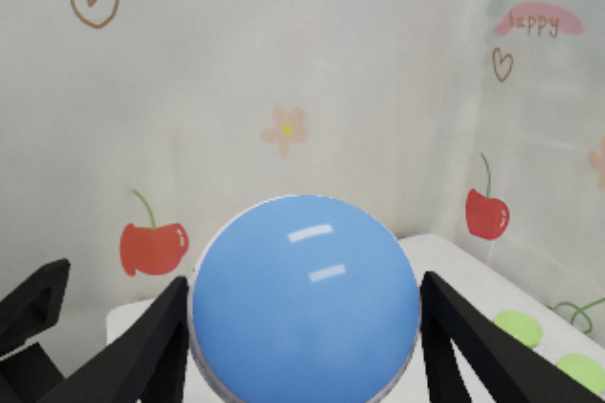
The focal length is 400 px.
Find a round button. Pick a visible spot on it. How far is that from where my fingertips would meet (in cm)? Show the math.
Where the fingertips would meet: pixel (305, 288), depth ~ 13.0 cm
Round button: pixel (270, 316), depth ~ 10.8 cm
Forward = object depth - fingertip depth = 10.8 - 13.0 = -2.2 cm
Right of the fingertips ~ -1.1 cm
Down from the fingertips ~ 0.4 cm
Straight-line distance = sqrt(forward**2 + right**2 + down**2) = sqrt((-2.2)**2 + (-1.1)**2 + 0.4**2) = 2.5 cm
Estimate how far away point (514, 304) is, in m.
0.524
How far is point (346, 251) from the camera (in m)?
0.115
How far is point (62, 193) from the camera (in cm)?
43.5
